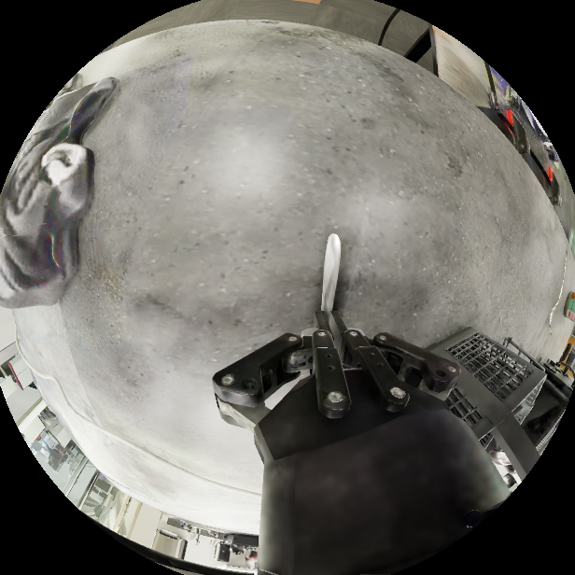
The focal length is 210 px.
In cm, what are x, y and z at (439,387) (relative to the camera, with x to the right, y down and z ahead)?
(7.4, 4.9, 7.5)

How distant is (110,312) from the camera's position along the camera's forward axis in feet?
0.556

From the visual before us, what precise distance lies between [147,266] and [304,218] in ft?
0.463

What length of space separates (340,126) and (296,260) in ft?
0.382

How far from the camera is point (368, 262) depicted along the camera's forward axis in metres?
0.158

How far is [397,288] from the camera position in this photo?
0.540 feet

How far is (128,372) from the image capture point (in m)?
0.193

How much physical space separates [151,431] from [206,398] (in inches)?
6.77

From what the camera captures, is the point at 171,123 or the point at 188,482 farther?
the point at 188,482

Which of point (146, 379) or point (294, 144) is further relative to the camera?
point (146, 379)

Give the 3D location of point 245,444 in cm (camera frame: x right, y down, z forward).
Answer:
(-5.9, 21.6, 22.6)

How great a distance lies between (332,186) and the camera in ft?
0.465

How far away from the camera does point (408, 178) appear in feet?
0.452

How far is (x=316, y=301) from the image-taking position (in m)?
0.167

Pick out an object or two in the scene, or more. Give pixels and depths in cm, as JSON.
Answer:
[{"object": "grey cloth", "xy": [73, 192], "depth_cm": 11.5}, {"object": "grey cutlery basket", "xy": [490, 398], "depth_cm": 8.8}, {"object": "silver fork", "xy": [327, 303], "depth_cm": 16.1}]

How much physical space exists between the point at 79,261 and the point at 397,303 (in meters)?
0.338

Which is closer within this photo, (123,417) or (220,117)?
(220,117)

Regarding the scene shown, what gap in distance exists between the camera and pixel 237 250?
0.508 feet
